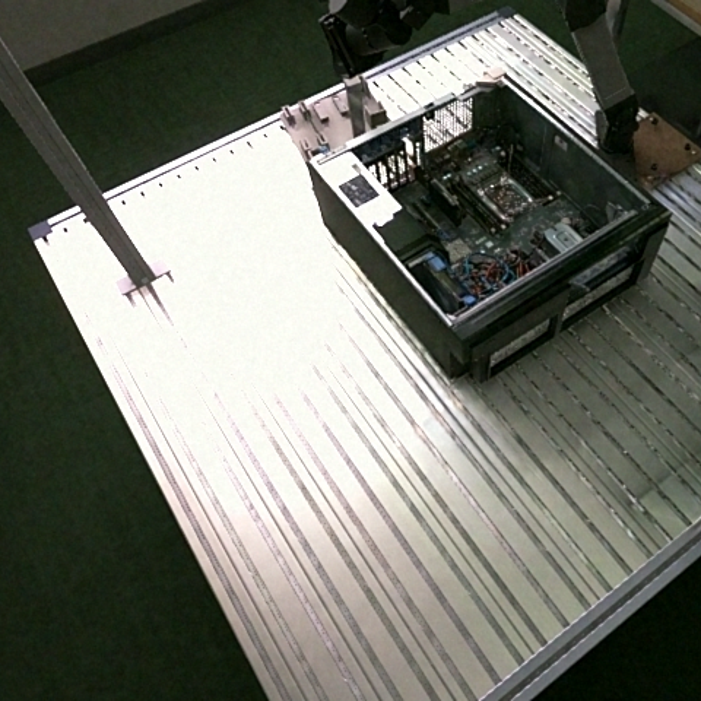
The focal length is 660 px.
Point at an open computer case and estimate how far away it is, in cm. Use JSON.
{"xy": [570, 200], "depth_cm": 126.3}
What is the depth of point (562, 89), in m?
1.465
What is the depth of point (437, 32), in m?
2.909
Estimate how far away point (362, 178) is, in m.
1.109
